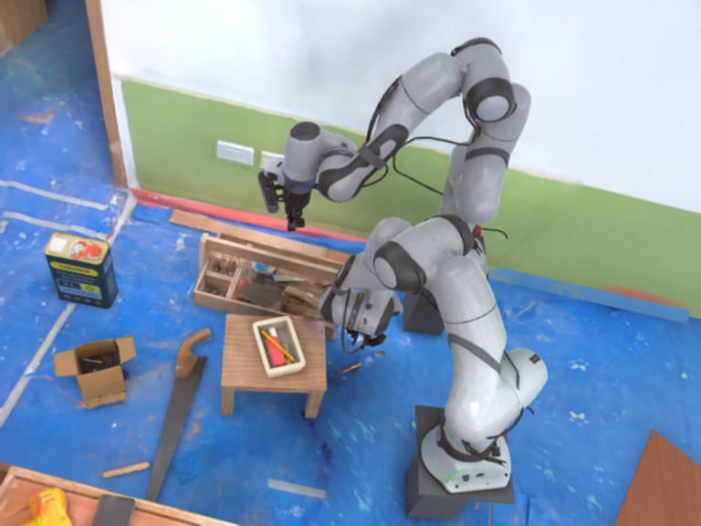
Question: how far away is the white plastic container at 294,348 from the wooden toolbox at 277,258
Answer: My estimate is 0.35 metres.

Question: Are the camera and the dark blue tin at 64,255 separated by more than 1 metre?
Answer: Yes

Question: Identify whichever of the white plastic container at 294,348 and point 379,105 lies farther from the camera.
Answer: The white plastic container at 294,348 is more distant.

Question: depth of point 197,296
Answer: I'd say 2.07 metres.

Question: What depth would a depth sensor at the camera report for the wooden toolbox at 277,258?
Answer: That's 2.05 metres.

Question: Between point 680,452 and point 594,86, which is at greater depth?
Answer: The farther one is point 680,452.

